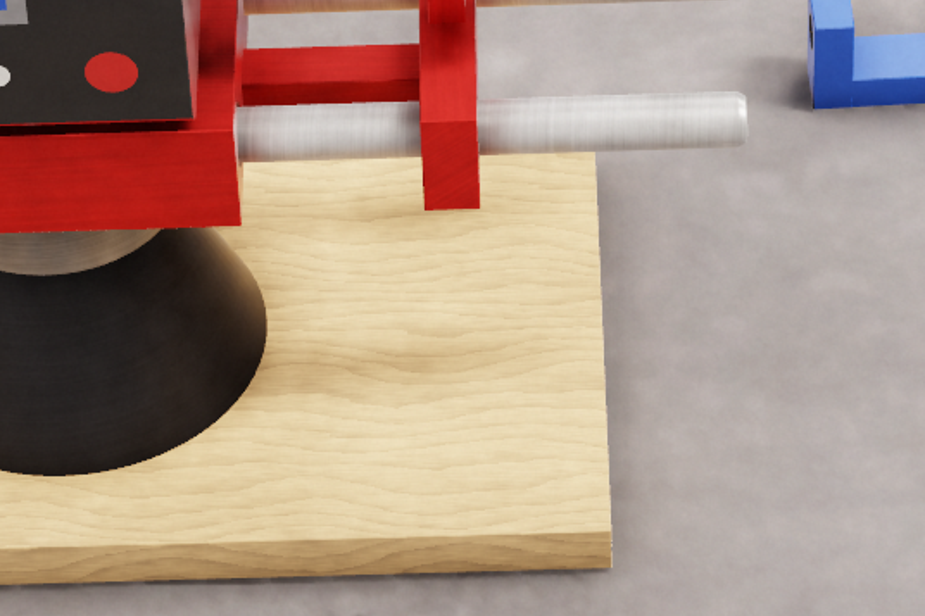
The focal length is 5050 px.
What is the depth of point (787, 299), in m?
1.17
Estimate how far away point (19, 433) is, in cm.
111.8
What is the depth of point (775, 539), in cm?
111.3
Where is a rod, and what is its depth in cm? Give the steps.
Pixel: (575, 116)
Opposite edges: (611, 95), (613, 151)
Apparent size = √((613 − 611)² + (151 − 95)²) = 56 px
Real size ≈ 1.2 cm
Distance from the camera = focal length × real size / apparent size = 5050 × 1.2 / 56 = 108.2 cm
